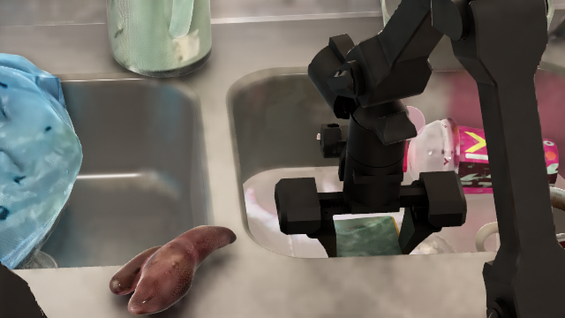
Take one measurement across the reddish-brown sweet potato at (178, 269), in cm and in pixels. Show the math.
Real size ≈ 4.4 cm
Edges: (158, 250), (192, 282)
Size in the image = √((192 - 158)² + (282 - 250)²) = 47 px
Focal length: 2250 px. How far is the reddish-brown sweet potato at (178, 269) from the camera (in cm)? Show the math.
Distance from the camera = focal length · real size / size in the image = 2250 · 4.4 / 47 = 210.6 cm
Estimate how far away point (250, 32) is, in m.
2.518
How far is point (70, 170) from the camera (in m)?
2.395
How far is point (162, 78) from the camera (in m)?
2.441
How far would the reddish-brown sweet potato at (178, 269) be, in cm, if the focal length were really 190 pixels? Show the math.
Distance from the camera = focal length · real size / size in the image = 190 · 4.4 / 47 = 17.8 cm
